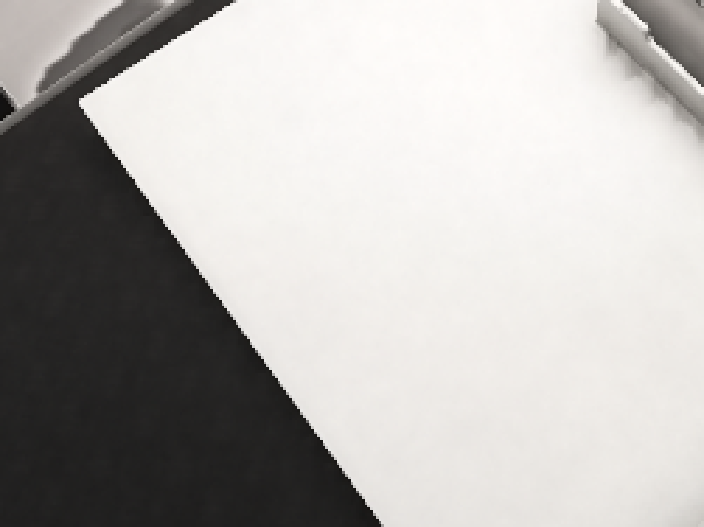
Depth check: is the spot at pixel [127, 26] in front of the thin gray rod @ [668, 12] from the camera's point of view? No.
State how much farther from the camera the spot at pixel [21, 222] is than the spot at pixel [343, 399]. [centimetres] 4.0cm.
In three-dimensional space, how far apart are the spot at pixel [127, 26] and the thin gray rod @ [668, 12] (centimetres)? 81.2cm.
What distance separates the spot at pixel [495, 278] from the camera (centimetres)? 23.5cm.
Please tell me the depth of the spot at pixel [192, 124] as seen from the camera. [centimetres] 26.2cm.
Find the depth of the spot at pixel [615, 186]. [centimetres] 23.8cm.
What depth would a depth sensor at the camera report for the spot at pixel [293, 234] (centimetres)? 24.7cm.
